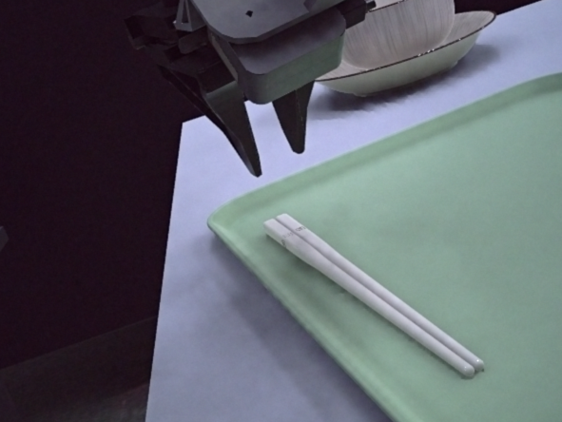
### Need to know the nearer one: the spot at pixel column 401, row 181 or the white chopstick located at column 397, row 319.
the white chopstick located at column 397, row 319

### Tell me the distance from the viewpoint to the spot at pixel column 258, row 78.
353 mm

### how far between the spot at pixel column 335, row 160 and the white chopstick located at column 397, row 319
258 mm

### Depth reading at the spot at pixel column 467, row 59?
865 mm

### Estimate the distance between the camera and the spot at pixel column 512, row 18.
982 mm

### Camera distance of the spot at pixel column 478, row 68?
813 mm

